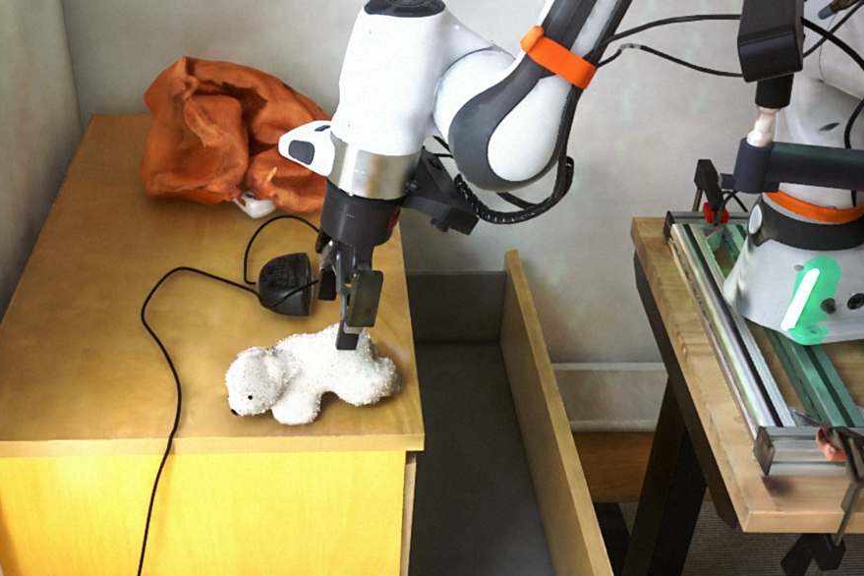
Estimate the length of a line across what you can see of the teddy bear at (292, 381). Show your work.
Physical span ~ 17.0 cm
Opposite edges: (229, 400), (380, 356)
Apparent span = sqrt((380 - 229)**2 + (400 - 356)**2) = 157 px
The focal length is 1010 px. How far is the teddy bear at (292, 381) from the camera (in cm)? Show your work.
Distance from the camera = focal length * physical span / apparent span = 1010 * 17.0 / 157 = 109.4 cm
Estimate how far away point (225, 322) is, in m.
1.220
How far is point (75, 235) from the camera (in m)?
1.374
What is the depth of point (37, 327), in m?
1.202
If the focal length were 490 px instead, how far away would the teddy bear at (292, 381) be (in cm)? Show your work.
Distance from the camera = focal length * physical span / apparent span = 490 * 17.0 / 157 = 53.1 cm
